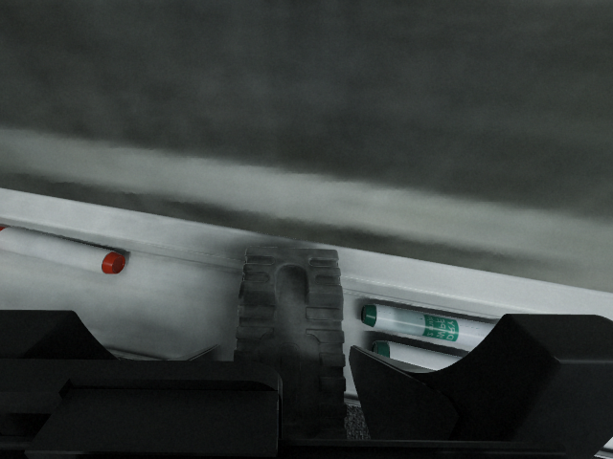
**what is distance of the spot at pixel (73, 428) to the camera
(Unit: centimeters)**
around 3 centimeters

**From this vantage point, how far off is the marker @ (85, 261) in centimeters?**
around 18 centimeters

**is the spot at pixel (465, 23) nearer to camera compared to the spot at pixel (398, 253)**
yes

**camera to the spot at pixel (456, 312) distance pls
(Unit: centimeters)**
around 21 centimeters

